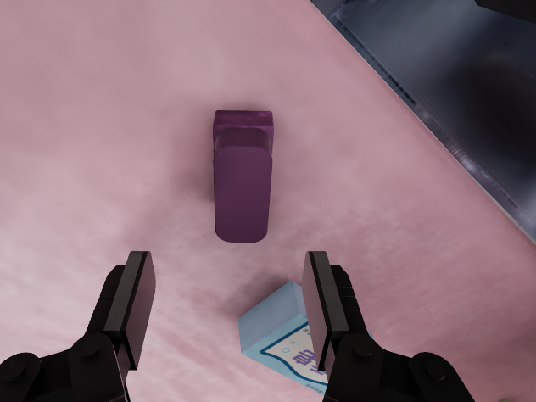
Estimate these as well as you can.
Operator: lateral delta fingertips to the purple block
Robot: About 0.7 cm right, I think.
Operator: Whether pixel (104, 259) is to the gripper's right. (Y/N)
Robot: N
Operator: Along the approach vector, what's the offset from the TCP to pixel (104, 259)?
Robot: It's 9.4 cm.
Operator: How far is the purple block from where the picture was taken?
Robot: 18.3 cm, roughly.
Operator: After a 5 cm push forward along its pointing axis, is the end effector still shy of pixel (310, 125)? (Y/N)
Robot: Y
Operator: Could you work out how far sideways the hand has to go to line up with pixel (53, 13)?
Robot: Best guess: 8.4 cm left.
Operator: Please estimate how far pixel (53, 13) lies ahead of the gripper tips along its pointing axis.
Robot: Pixel (53, 13) is 9.5 cm ahead.
